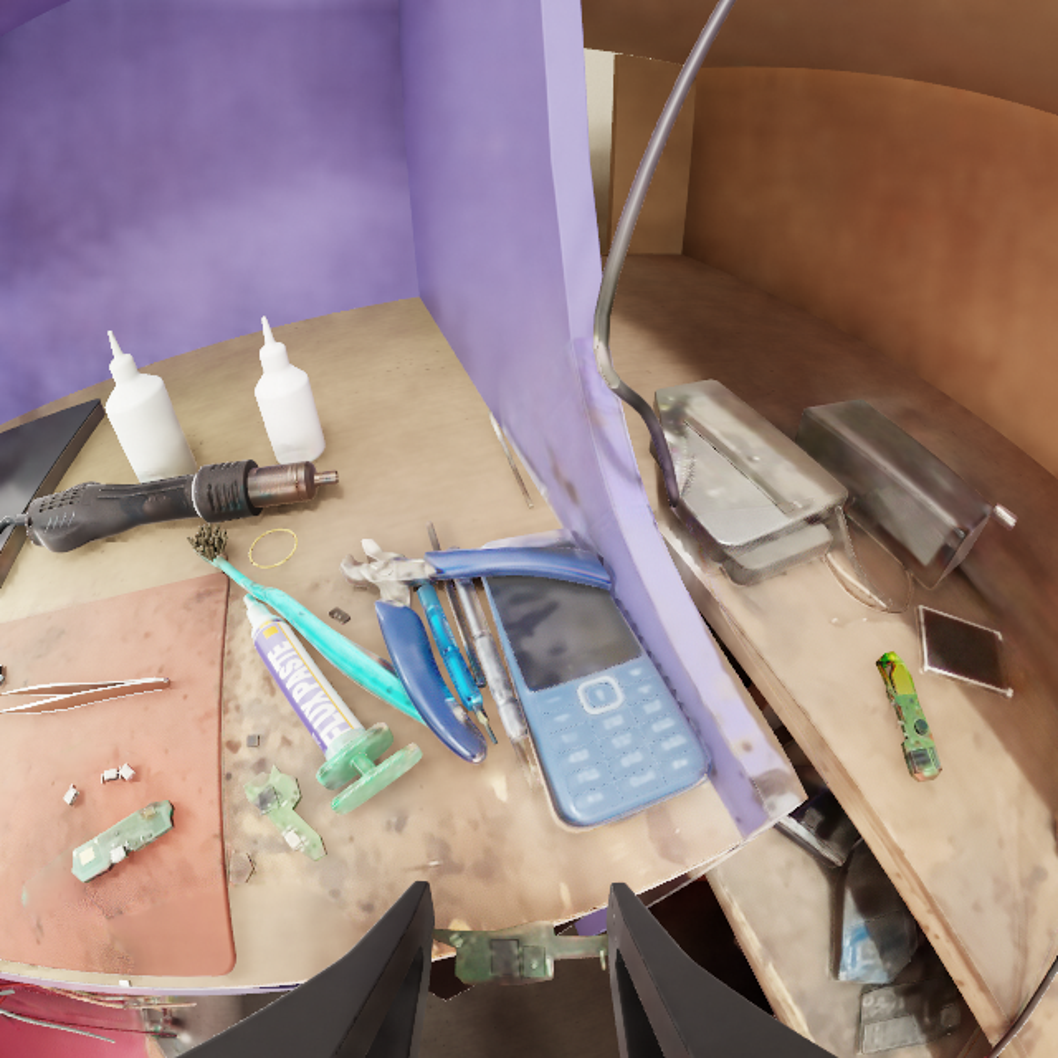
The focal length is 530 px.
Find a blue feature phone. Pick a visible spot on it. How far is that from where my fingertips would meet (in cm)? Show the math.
Where the fingertips would meet: at (519, 902), depth ≈ 9.7 cm
Blue feature phone: at (630, 759), depth ≈ 16.9 cm
Forward = object depth - fingertip depth = 16.9 - 9.7 = 7.2 cm
Right of the fingertips ≈ 3.7 cm
Down from the fingertips ≈ -0.2 cm
Total distance = √(forward² + right² + down²) = √(7.2² + 3.7² + (-0.2)²) = 8.1 cm
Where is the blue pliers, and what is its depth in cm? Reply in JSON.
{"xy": [467, 743], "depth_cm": 17.0}
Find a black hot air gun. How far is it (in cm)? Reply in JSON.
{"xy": [88, 501], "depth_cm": 24.3}
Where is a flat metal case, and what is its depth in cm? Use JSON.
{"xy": [719, 433], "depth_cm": 29.6}
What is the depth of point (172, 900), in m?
0.129
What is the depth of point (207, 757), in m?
0.173
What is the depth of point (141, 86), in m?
0.273
